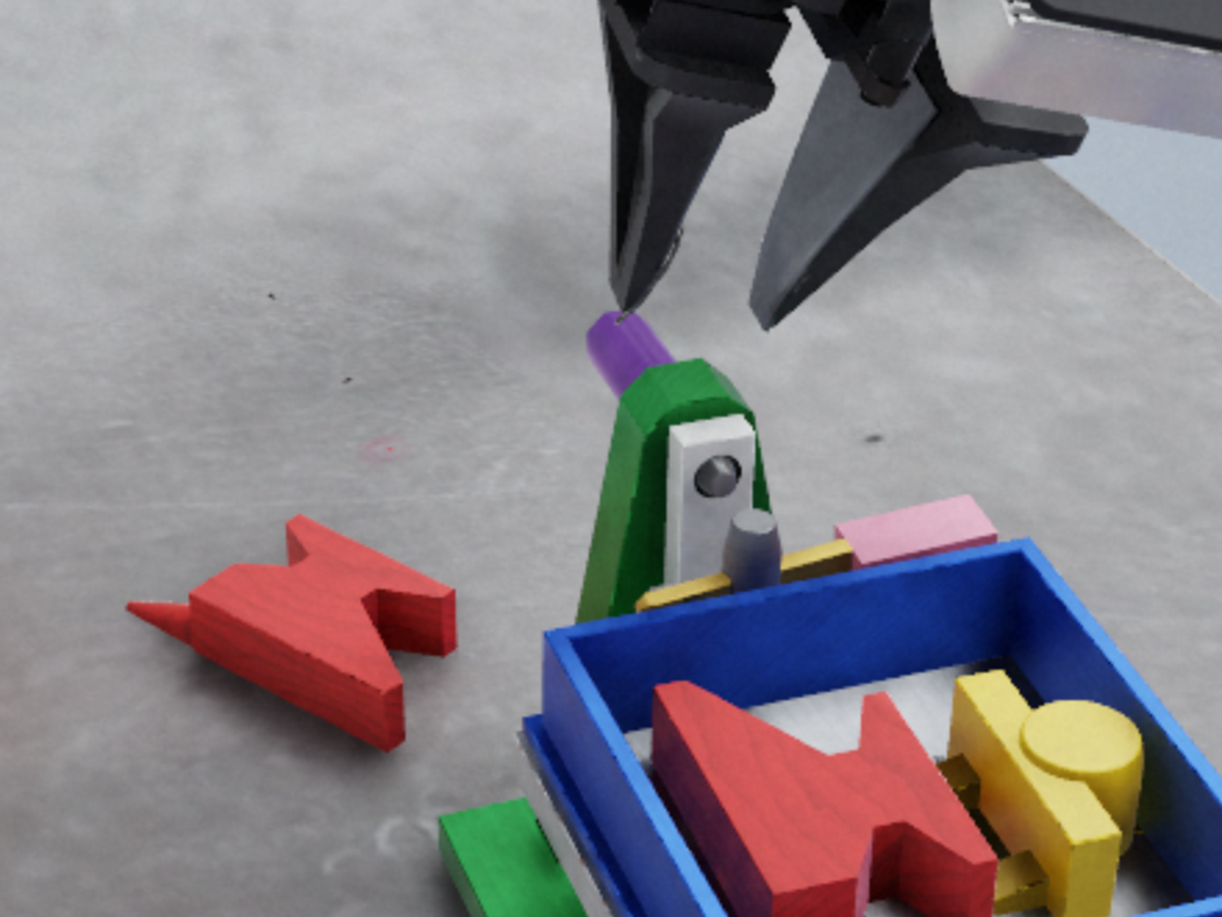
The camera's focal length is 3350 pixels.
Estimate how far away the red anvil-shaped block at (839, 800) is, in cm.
63.2
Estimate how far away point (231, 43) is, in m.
1.097
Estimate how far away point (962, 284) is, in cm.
96.9
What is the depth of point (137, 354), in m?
0.937
